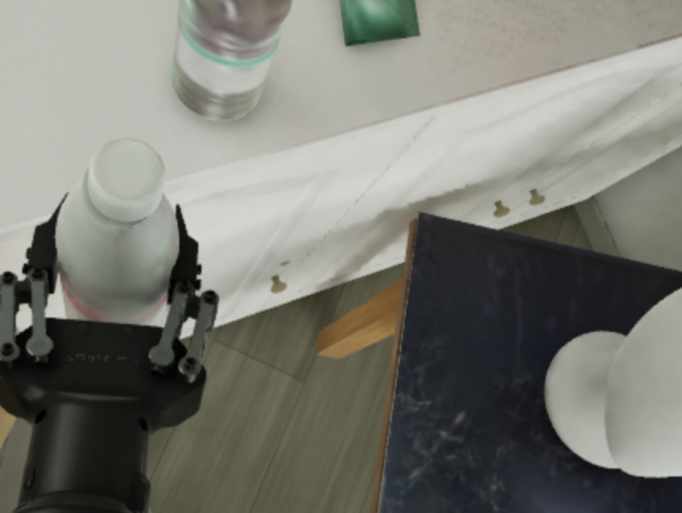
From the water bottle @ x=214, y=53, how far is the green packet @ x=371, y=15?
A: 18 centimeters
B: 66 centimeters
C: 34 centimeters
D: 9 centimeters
A
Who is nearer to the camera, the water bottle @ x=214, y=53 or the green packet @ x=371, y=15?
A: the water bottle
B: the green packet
A
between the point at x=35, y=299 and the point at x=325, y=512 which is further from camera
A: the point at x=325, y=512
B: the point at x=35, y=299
A
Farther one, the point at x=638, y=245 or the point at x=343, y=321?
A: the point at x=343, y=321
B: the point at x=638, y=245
B
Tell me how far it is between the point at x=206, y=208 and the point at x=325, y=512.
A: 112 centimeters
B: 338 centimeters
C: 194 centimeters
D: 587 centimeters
A
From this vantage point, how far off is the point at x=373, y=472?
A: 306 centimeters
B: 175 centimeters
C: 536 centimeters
B
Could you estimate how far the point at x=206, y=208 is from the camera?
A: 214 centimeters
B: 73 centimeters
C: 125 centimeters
B
